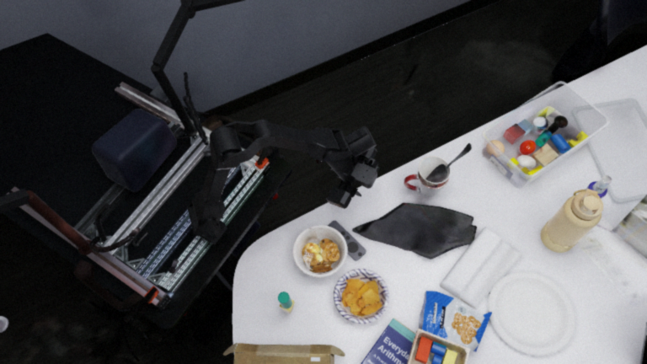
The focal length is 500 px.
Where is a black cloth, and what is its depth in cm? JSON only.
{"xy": [443, 228], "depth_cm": 145.1}
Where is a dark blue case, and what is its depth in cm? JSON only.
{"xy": [147, 132], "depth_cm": 138.4}
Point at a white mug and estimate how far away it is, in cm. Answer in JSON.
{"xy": [427, 189], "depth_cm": 143.5}
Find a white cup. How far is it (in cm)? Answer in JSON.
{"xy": [426, 165], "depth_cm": 146.5}
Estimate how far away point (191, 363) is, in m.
2.079
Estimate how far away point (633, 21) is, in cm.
194.6
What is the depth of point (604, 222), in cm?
144.5
